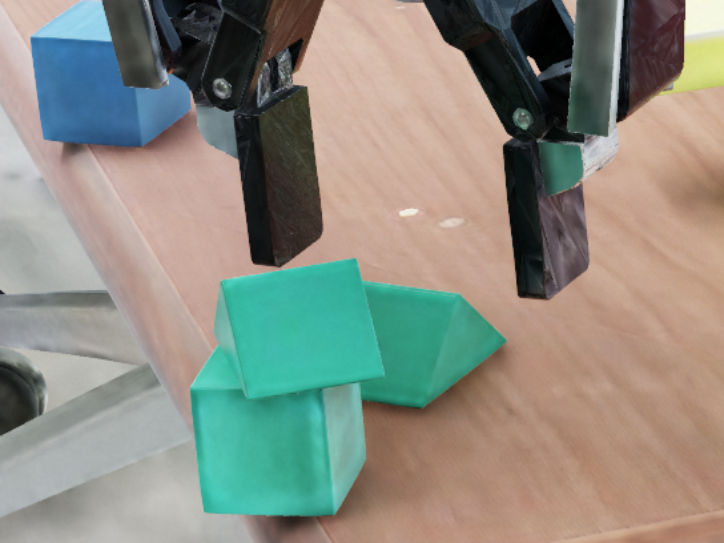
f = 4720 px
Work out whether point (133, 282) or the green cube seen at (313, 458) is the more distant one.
Point (133, 282)
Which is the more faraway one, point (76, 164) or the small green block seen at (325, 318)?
Point (76, 164)
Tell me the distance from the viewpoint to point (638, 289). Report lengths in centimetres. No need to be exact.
Around 110 cm
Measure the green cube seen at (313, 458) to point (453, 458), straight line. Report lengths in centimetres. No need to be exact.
Around 4 cm
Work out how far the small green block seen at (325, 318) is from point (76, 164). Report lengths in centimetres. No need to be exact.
Around 24 cm
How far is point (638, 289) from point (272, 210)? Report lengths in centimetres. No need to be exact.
Around 9 cm
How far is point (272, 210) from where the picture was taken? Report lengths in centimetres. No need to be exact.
Around 106 cm
